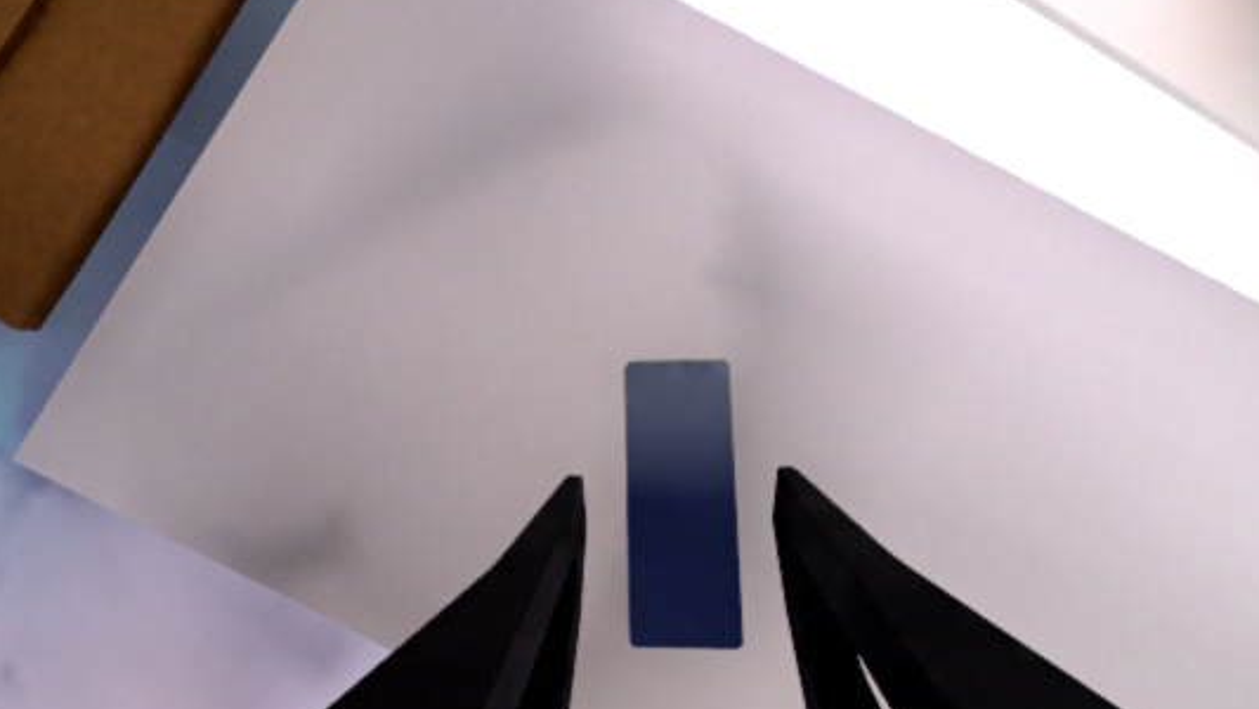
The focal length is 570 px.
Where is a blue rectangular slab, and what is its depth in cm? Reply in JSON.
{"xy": [688, 417], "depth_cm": 11.8}
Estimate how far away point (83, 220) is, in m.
0.143
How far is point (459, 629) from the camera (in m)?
0.064
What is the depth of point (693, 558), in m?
0.116
